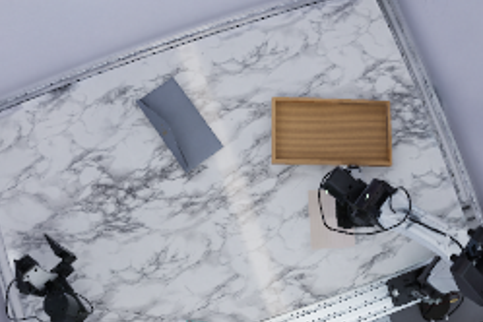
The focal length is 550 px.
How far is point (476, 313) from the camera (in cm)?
123.3
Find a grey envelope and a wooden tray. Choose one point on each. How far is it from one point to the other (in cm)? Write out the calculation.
Grey envelope: at (165, 111), depth: about 133.6 cm
Wooden tray: at (315, 121), depth: about 130.9 cm
Gap in the image plane: about 36.2 cm
Depth gap = 133.6 - 130.9 = 2.7 cm
Straight-line distance = sqrt(gap in the image plane^2 + depth gap^2) = sqrt(36.2^2 + 2.7^2) = 36.3 cm
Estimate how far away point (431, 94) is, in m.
1.354
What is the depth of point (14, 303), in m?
1.336
